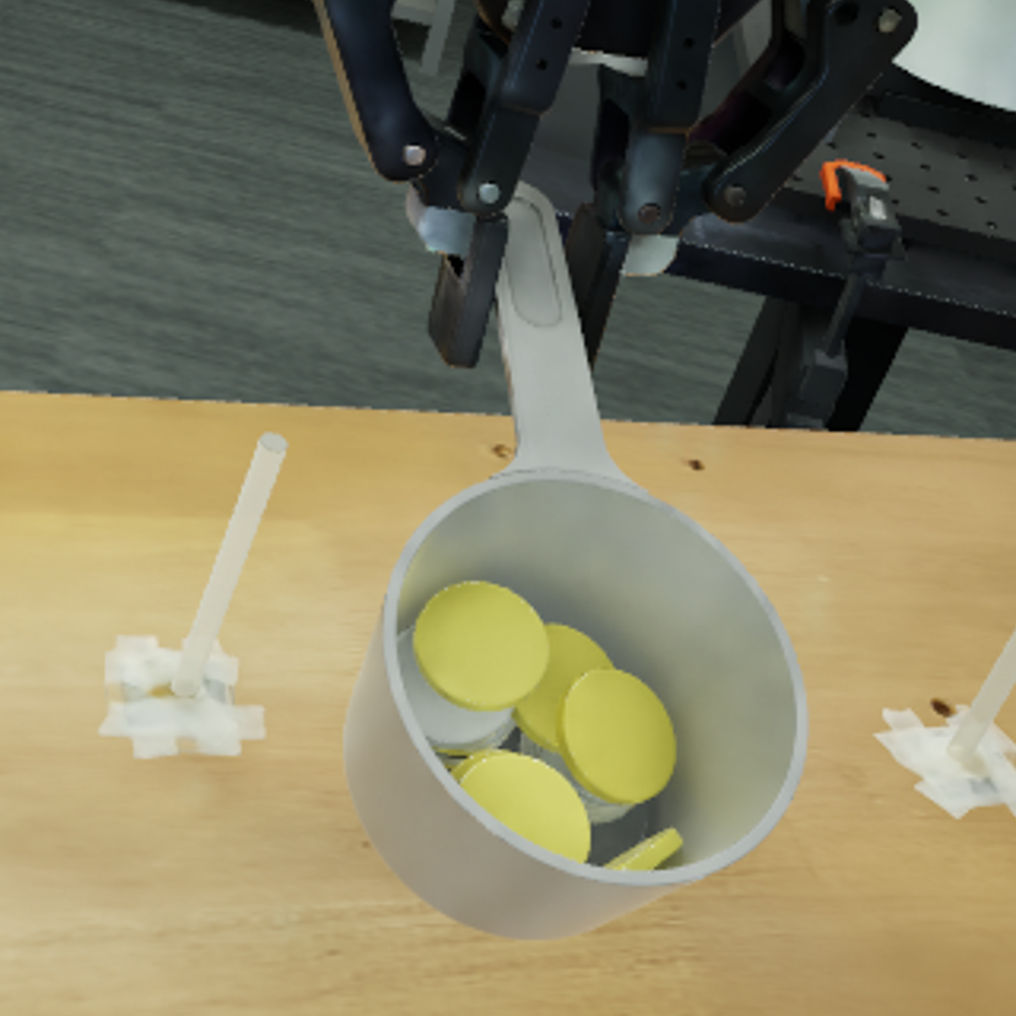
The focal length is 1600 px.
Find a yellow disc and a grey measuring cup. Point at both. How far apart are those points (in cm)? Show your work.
Yellow disc: at (484, 642), depth ≈ 34.0 cm
Grey measuring cup: at (639, 611), depth ≈ 34.9 cm
Difference in the image plane ≈ 3.5 cm
Depth difference = 34.9 − 34.0 = 0.9 cm
Straight-line distance = √(difference in the image plane² + depth difference²) = √(3.5² + 0.9²) = 3.6 cm
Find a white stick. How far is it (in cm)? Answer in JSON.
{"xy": [211, 601], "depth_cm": 44.8}
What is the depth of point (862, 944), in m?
0.45
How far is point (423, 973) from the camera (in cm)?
41.0
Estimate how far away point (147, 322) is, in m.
1.99
